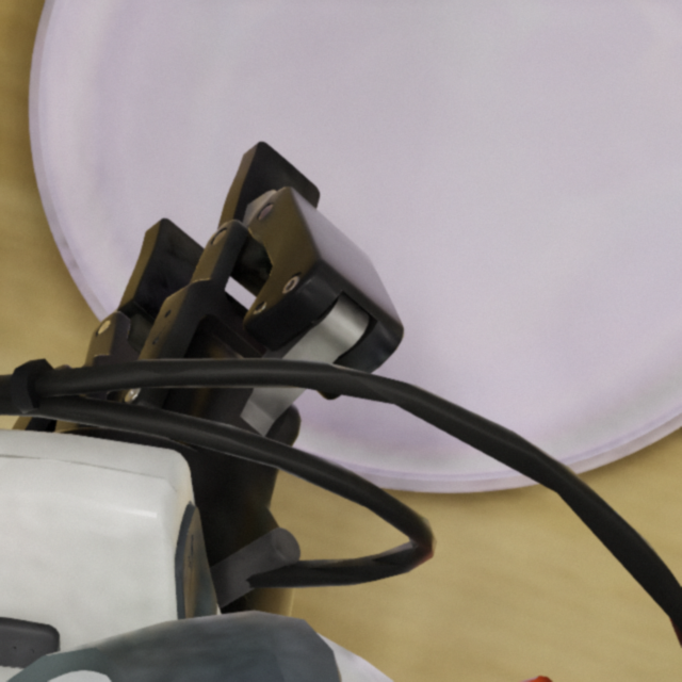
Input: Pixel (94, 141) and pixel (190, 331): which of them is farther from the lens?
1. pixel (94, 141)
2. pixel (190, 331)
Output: 1.
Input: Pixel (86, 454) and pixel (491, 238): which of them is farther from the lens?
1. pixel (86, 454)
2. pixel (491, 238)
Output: 2.
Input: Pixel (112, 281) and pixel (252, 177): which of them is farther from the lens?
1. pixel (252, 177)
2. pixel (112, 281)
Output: 2.
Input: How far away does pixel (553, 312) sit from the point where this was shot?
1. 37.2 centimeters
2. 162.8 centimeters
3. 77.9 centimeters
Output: 3.
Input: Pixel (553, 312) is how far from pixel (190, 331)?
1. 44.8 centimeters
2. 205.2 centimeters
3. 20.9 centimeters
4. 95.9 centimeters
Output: 3.
